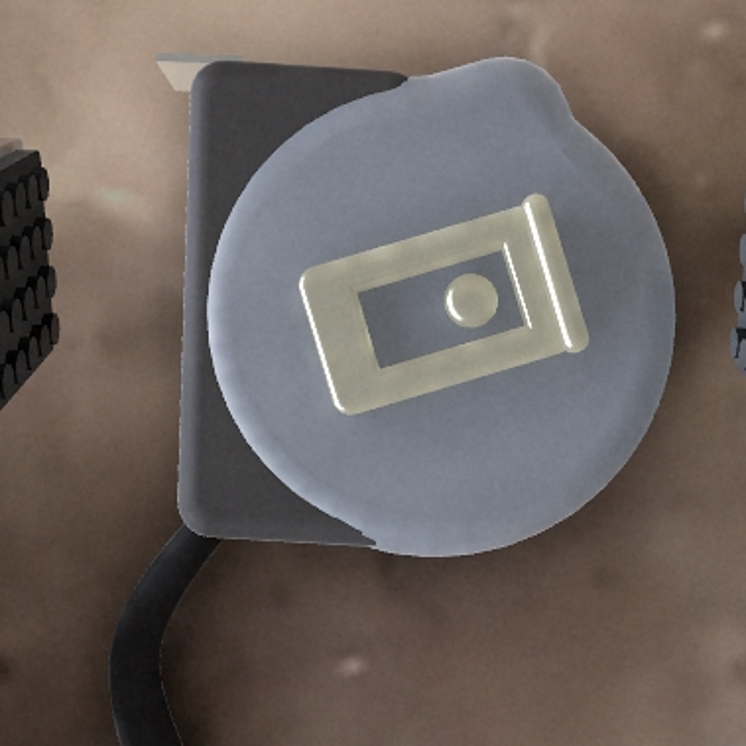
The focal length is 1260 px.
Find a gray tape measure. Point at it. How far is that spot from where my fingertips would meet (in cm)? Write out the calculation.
Where the fingertips would meet: pixel (398, 244), depth: about 13.1 cm
Gray tape measure: pixel (495, 317), depth: about 14.2 cm
Forward = object depth - fingertip depth = 14.2 - 13.1 = 1.1 cm
Right of the fingertips: about 1.1 cm
Down from the fingertips: about 0.7 cm
Distance = sqrt(forward^2 + right^2 + down^2) = sqrt(1.1^2 + 1.1^2 + 0.7^2) = 1.7 cm
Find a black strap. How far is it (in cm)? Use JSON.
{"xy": [144, 699], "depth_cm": 16.0}
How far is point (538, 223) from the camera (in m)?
0.137
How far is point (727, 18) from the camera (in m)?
0.170
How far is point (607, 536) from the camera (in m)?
0.167
